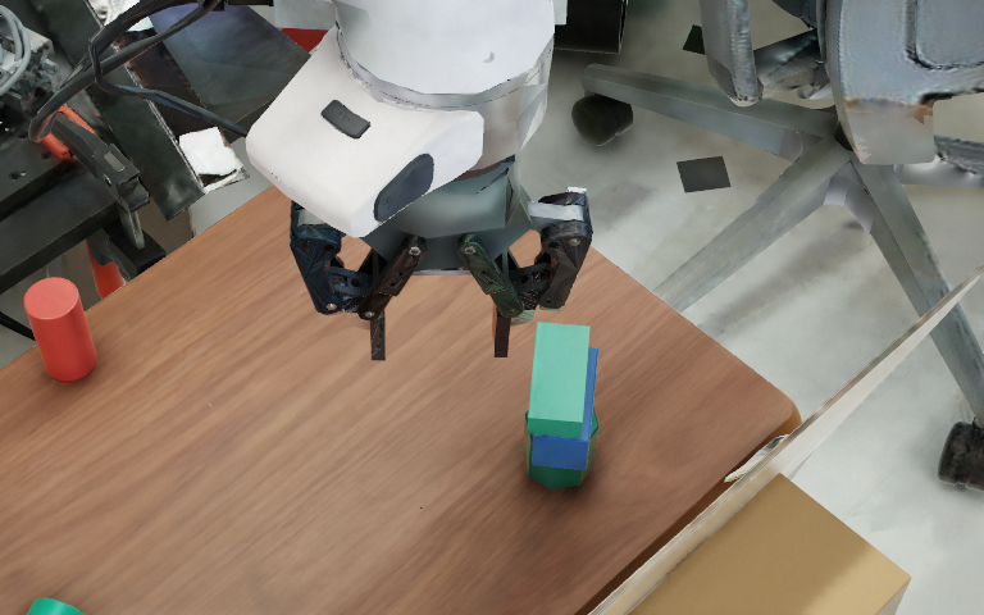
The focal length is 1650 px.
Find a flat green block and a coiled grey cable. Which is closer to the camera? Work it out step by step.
Flat green block: pixel (564, 385), depth ≈ 84.1 cm
Coiled grey cable: pixel (7, 81), depth ≈ 107.7 cm
Comparison: 84.1 < 107.7
Closer: flat green block
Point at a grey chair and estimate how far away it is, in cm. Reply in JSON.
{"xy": [894, 98], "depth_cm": 137.9}
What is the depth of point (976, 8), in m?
1.33
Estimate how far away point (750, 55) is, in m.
1.45
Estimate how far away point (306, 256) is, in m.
0.76
